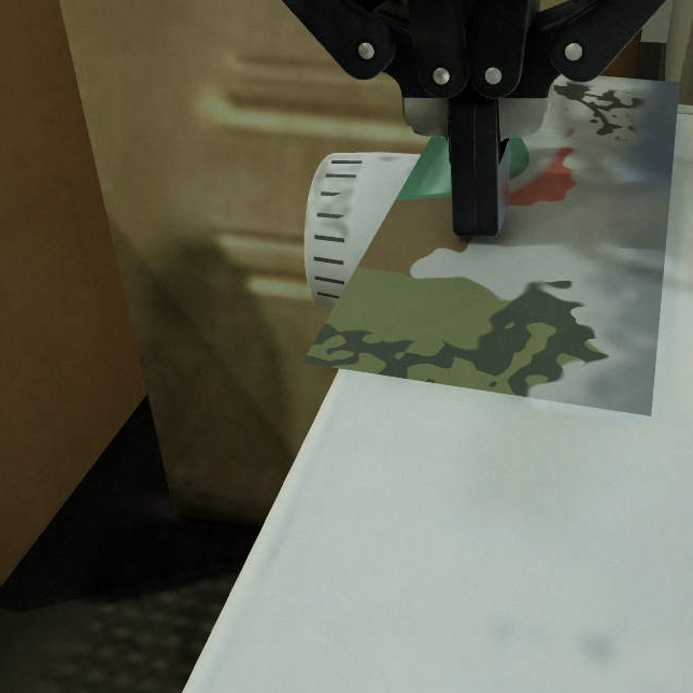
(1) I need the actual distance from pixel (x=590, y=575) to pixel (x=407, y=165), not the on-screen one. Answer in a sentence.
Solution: The distance separating pixel (x=590, y=575) and pixel (x=407, y=165) is roughly 0.200 m.
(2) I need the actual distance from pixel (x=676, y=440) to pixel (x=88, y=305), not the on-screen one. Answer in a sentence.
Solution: The distance separating pixel (x=676, y=440) and pixel (x=88, y=305) is roughly 0.904 m.
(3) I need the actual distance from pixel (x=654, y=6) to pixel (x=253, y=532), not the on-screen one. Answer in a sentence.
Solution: The distance separating pixel (x=654, y=6) and pixel (x=253, y=532) is roughly 0.881 m.
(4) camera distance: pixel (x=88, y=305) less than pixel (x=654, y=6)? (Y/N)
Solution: N.
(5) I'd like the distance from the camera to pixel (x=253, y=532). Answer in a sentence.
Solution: Relative to the camera, pixel (x=253, y=532) sits at a depth of 1.030 m.
